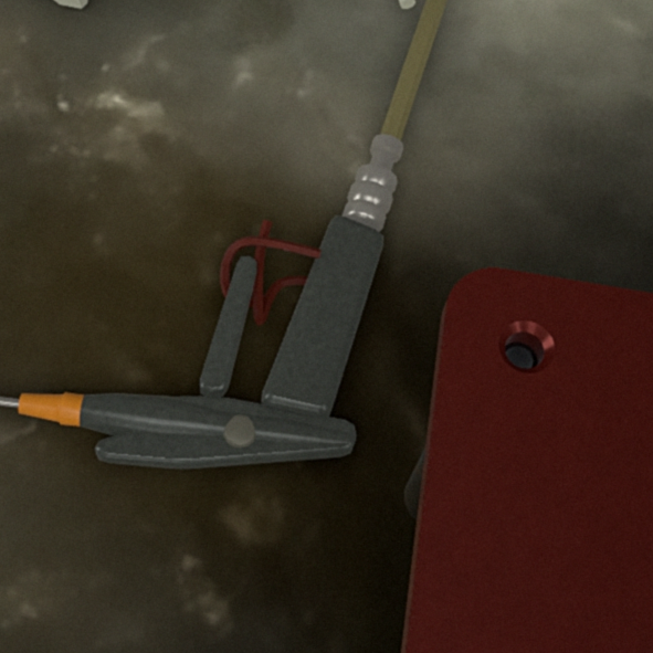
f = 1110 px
<question>ok so the grey air blower gun near [314, 371] and point [476, 499], which one is further away from the camera in this shot
A) point [476, 499] B) the grey air blower gun near [314, 371]</question>
<answer>B) the grey air blower gun near [314, 371]</answer>
<question>Depth to point [629, 598], please.
A) 215.2 cm B) 48.3 cm C) 102.0 cm D) 22.9 cm</question>
<answer>D) 22.9 cm</answer>
<question>Point [307, 369] is less than 30 cm from camera, true?
A) Yes B) No</question>
<answer>B) No</answer>
<question>From where the camera sits, does point [604, 315] lie nearer than point [326, 314]?
A) No B) Yes</question>
<answer>B) Yes</answer>
<question>what depth is point [592, 368] at
A) 24.9 cm B) 11.9 cm</question>
<answer>A) 24.9 cm</answer>
<question>Would point [297, 330] be more than 30 cm from the camera in this shot?
A) Yes B) No</question>
<answer>A) Yes</answer>
<question>I need the actual distance from point [326, 314] to the grey air blower gun near [314, 371], not the on-screen one.
A) 5.6 cm B) 1.5 cm C) 2.9 cm D) 10.8 cm</question>
<answer>C) 2.9 cm</answer>
